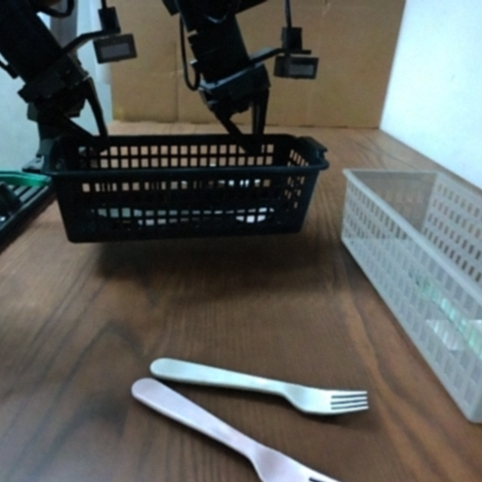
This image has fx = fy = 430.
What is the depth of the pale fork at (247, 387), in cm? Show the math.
Physical size ~ 15.8 cm
Edges: (150, 371), (367, 407)
Size in the image = sqrt((367 - 150)**2 + (407 - 371)**2) = 220 px
Distance from the camera = focal length * physical size / size in the image = 430 * 15.8 / 220 = 30.9 cm
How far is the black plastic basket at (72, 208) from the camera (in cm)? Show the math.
Physical size ~ 26.9 cm
Edges: (53, 190), (316, 184)
Size in the image = sqrt((316 - 53)**2 + (190 - 184)**2) = 263 px
Distance from the camera = focal length * physical size / size in the image = 430 * 26.9 / 263 = 44.0 cm
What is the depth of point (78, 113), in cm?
78.7
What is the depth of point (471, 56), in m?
0.832
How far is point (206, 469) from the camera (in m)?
0.270
